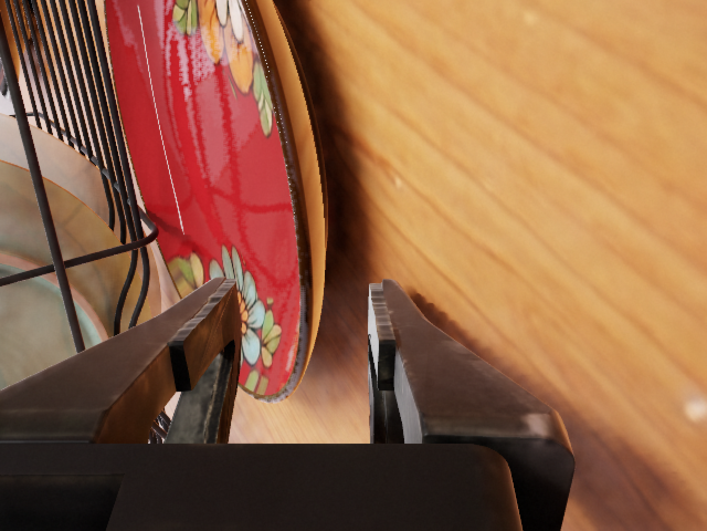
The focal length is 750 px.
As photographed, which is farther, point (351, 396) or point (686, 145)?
point (351, 396)

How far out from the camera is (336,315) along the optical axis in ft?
0.69

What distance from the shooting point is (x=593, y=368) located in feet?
0.40

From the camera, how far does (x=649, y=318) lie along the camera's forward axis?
110 millimetres

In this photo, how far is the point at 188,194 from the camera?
282 millimetres

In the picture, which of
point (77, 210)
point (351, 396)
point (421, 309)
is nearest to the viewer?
point (421, 309)

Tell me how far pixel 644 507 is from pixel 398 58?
93mm

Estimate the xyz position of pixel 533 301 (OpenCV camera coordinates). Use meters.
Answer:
(0.032, 0.006, 0.132)

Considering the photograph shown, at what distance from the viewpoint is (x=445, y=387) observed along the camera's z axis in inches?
4.10

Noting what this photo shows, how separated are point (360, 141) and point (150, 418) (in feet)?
0.28

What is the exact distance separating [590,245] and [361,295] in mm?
86

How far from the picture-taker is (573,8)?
106mm

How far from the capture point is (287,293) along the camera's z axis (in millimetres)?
218

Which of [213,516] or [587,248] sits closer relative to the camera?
[213,516]

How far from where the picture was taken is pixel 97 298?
31.2 centimetres

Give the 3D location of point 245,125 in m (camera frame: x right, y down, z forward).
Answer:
(-0.030, -0.039, 0.212)

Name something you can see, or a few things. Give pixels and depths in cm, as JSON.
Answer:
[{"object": "black wire dish rack", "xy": [51, 235], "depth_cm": 23.7}]

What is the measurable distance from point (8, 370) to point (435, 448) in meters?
0.24
